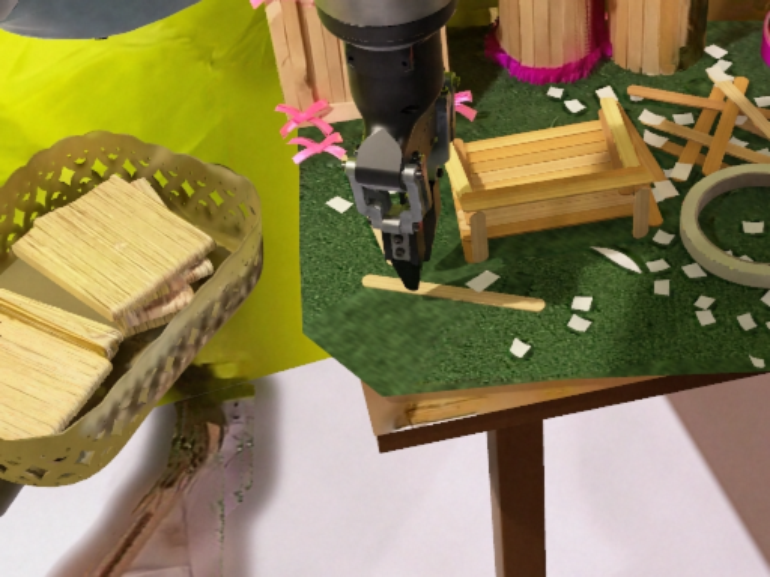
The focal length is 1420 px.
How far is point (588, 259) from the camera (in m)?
0.84
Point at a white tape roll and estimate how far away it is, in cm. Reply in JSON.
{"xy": [698, 242], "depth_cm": 82.5}
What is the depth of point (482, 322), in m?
0.81
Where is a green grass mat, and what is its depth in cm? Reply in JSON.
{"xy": [336, 259], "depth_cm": 85.8}
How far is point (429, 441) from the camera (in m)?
0.78
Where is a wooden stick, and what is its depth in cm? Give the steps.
Position in the image: (450, 292)
Edges: (362, 280), (545, 306)
Apparent size = √((545 - 362)² + (306 - 280)²) = 185 px
Actual size ≈ 11.0 cm
Distance = focal length × actual size / apparent size = 1420 × 11.0 / 185 = 84.4 cm
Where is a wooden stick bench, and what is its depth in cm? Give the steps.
Position in the image: (585, 184)
Edges: (454, 203), (641, 163)
Apparent size = √((641 - 454)² + (203 - 163)²) = 191 px
Actual size ≈ 11.5 cm
Distance = focal length × actual size / apparent size = 1420 × 11.5 / 191 = 85.5 cm
